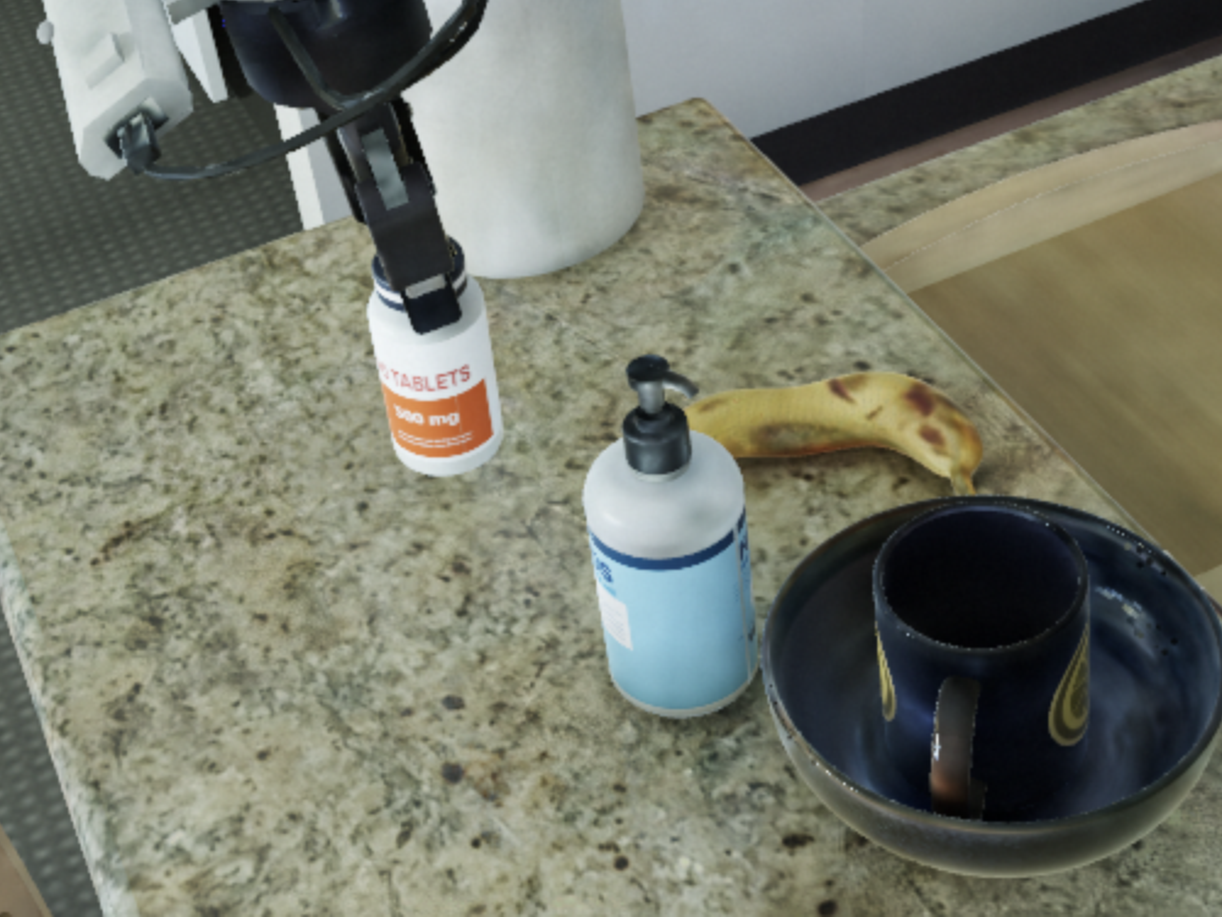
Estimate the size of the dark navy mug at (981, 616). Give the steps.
Actual span ≈ 12.6 cm
Opposite edges: (975, 501), (993, 811)
Span in pixels = √((993 - 975)² + (811 - 501)²) = 311 px
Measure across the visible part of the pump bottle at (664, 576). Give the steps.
Actual span ≈ 6.6 cm
Opposite edges: (596, 584), (750, 567)
Span in pixels = √((750 - 596)² + (584 - 567)²) = 155 px
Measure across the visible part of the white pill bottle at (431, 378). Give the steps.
Actual span ≈ 4.9 cm
Opposite edges: (381, 387), (493, 369)
Span in pixels = √((493 - 381)² + (387 - 369)²) = 113 px
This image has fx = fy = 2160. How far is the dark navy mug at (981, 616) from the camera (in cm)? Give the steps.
Distance = focal length × actual span / span in pixels = 2160 × 12.6 / 311 = 87.5 cm
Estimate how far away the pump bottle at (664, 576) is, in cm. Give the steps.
Distance = focal length × actual span / span in pixels = 2160 × 6.6 / 155 = 92.0 cm
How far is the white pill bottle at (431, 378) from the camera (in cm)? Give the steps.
Distance = focal length × actual span / span in pixels = 2160 × 4.9 / 113 = 93.7 cm
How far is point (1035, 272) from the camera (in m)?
1.306
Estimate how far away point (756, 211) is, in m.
1.250
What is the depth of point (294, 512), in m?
1.094
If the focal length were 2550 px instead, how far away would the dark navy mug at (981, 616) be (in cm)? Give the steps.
Distance = focal length × actual span / span in pixels = 2550 × 12.6 / 311 = 103.3 cm
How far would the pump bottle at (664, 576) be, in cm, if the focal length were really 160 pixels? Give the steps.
Distance = focal length × actual span / span in pixels = 160 × 6.6 / 155 = 6.8 cm
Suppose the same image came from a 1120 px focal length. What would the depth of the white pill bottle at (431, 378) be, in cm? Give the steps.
Distance = focal length × actual span / span in pixels = 1120 × 4.9 / 113 = 48.6 cm
